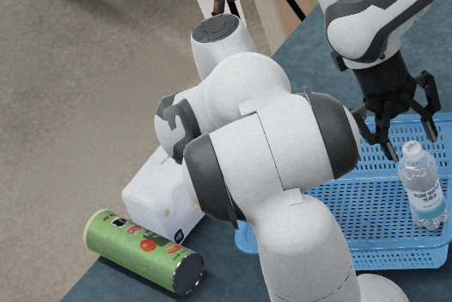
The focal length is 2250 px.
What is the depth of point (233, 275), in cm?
350.0
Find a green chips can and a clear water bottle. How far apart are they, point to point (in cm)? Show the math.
Green chips can: pixel (154, 255), depth: about 347.3 cm
Clear water bottle: pixel (424, 188), depth: about 339.4 cm
Difference across the image: about 42.7 cm
Depth difference = 347.3 - 339.4 = 7.9 cm
Straight-line distance = sqrt(difference across the image^2 + depth difference^2) = sqrt(42.7^2 + 7.9^2) = 43.4 cm
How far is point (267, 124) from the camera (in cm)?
269.9
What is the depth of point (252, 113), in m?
2.75
